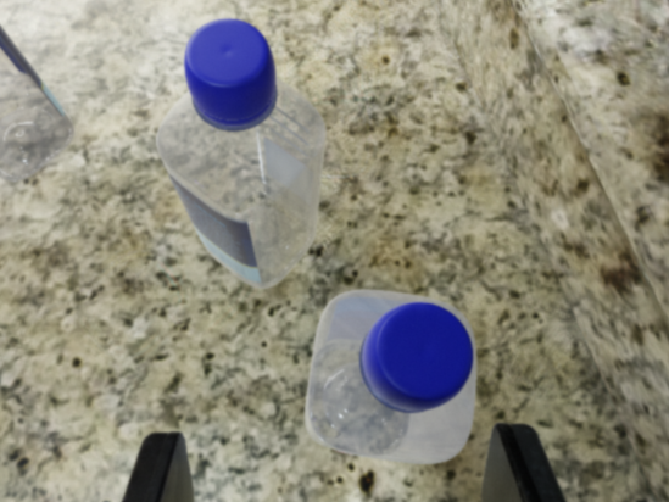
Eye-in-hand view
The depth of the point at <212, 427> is 31.0cm.
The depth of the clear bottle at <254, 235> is 24.2cm.
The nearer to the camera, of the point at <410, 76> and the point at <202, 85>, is the point at <202, 85>.
